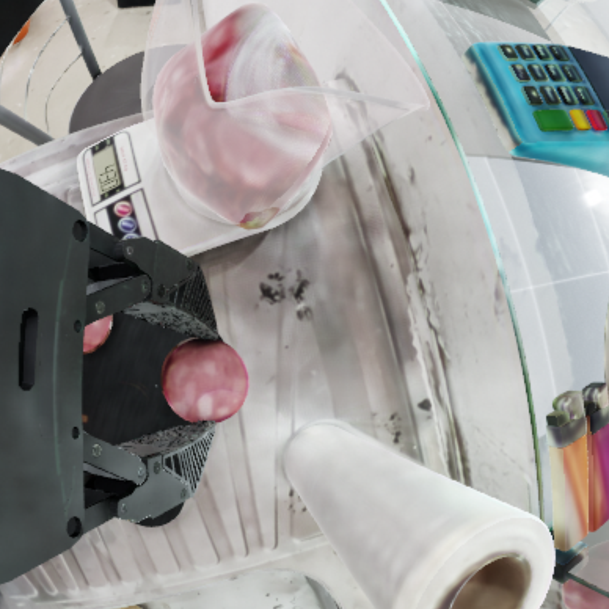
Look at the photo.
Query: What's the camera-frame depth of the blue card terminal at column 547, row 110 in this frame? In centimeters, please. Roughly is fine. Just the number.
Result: 14
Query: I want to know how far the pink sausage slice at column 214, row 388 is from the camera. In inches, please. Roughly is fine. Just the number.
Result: 8
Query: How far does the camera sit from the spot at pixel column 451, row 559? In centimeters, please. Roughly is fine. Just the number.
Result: 8
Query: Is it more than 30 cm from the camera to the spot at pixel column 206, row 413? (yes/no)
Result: no
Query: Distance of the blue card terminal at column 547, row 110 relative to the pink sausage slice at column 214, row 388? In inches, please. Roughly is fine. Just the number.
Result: 9
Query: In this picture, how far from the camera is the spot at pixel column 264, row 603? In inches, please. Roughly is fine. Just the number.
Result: 13
